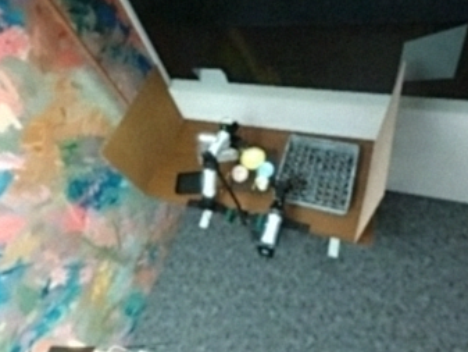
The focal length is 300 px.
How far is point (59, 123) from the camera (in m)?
1.570
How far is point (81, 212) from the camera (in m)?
1.817
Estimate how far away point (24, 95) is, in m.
1.382
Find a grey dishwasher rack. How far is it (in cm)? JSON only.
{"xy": [349, 148], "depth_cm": 213.0}
